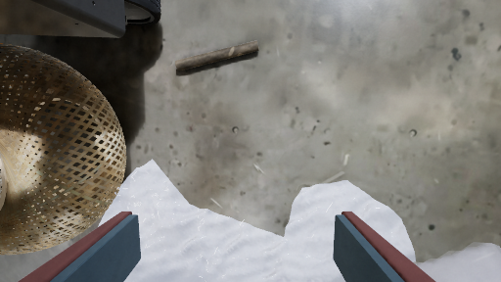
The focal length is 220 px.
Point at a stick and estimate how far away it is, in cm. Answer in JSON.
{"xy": [252, 44], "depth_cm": 46.4}
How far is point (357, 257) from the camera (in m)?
0.068
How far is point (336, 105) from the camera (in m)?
0.491
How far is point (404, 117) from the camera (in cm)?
48.1
